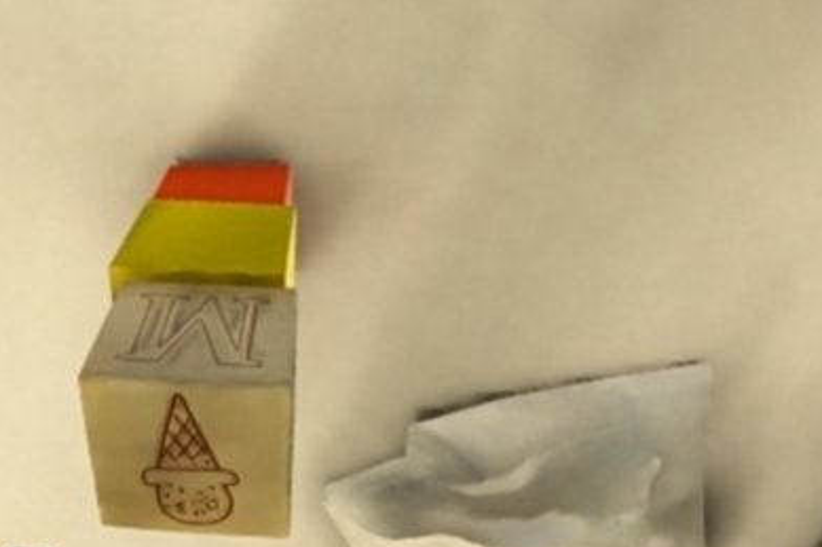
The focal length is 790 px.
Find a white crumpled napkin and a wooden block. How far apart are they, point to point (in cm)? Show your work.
White crumpled napkin: pixel (596, 486), depth ≈ 22.2 cm
Wooden block: pixel (163, 450), depth ≈ 10.8 cm
Gap in the image plane ≈ 11.6 cm
Depth gap = 22.2 - 10.8 = 11.4 cm
Straight-line distance = sqrt(gap in the image plane^2 + depth gap^2) = sqrt(11.6^2 + 11.4^2) = 16.3 cm
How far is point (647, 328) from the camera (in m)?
0.20
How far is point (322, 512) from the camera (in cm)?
22.8
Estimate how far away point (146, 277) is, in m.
0.13
